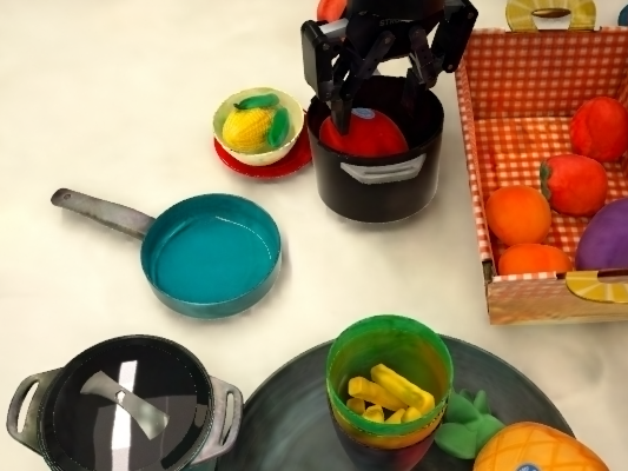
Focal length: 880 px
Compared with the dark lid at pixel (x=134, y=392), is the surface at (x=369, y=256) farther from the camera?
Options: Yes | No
Yes
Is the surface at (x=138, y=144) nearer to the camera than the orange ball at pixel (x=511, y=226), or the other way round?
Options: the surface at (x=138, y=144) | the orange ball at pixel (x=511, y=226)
the orange ball at pixel (x=511, y=226)
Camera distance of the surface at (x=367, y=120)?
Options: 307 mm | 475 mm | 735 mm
735 mm
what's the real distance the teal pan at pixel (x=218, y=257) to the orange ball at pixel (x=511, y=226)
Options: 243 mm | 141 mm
243 mm
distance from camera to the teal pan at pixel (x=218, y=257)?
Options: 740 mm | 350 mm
740 mm
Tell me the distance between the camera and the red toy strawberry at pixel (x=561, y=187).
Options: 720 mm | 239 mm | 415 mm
720 mm
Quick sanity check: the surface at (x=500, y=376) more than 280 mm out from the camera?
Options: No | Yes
Yes
